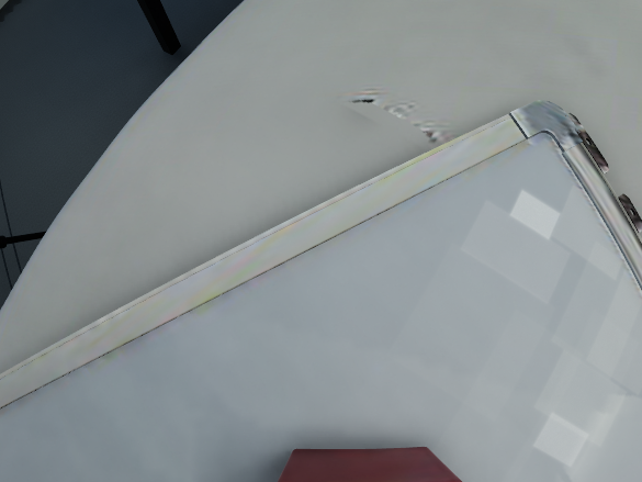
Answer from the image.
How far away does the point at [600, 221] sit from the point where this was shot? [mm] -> 165 mm.
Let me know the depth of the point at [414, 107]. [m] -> Around 0.196 m.
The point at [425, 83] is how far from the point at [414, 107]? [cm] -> Somewhere around 1.5 cm.
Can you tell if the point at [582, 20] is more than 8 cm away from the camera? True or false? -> true
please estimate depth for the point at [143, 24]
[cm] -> 115.7 cm from the camera.
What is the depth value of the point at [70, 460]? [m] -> It's roughly 0.147 m from the lens.
